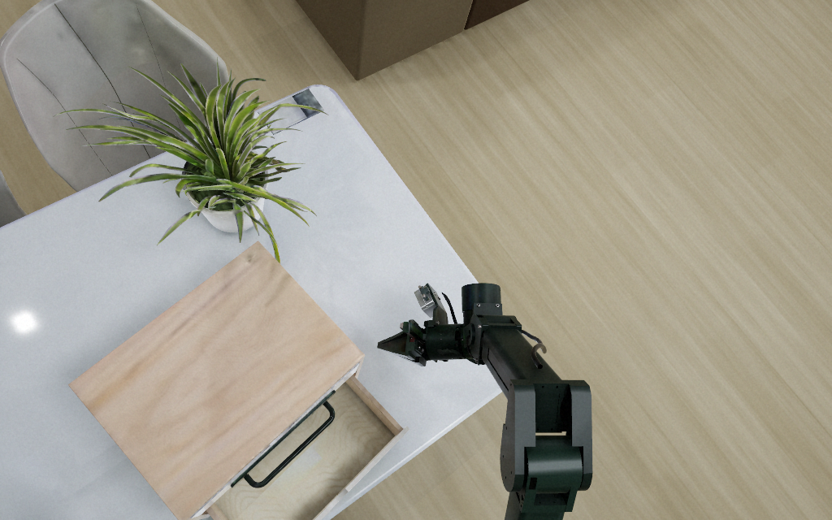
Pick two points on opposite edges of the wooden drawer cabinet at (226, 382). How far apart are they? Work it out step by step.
Real size ≈ 43.5 cm
Opposite edges: (167, 309), (330, 510)
Size in pixels = √((330 − 167)² + (510 − 309)²) = 259 px
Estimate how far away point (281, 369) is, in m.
0.912
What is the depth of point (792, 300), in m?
2.229
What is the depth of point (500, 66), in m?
2.421
